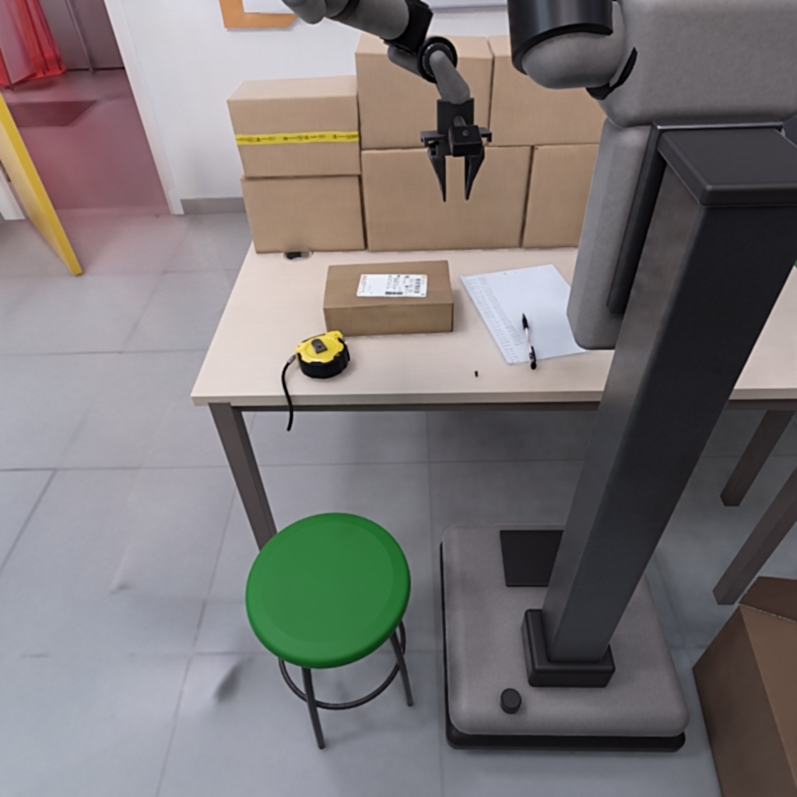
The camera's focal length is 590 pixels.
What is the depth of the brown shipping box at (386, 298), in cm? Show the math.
Physical span ≈ 24.0 cm
Edge pixels: (323, 301), (452, 296)
Apparent span = sqrt((452 - 323)^2 + (301 - 296)^2) = 129 px
Distance = focal length * physical span / apparent span = 590 * 24.0 / 129 = 109.8 cm
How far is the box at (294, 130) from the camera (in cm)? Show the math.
Physical span ≈ 19.2 cm
Edge pixels: (291, 78), (297, 175)
Apparent span = sqrt((297 - 291)^2 + (175 - 78)^2) = 97 px
Distance = focal length * physical span / apparent span = 590 * 19.2 / 97 = 116.8 cm
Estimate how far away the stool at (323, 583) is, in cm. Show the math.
Physical span ≈ 38.5 cm
Edge pixels: (294, 522), (378, 695)
Apparent span = sqrt((378 - 294)^2 + (695 - 522)^2) = 192 px
Distance = focal length * physical span / apparent span = 590 * 38.5 / 192 = 118.3 cm
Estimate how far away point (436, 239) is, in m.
1.333
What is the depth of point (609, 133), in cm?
62.7
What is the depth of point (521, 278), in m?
1.252
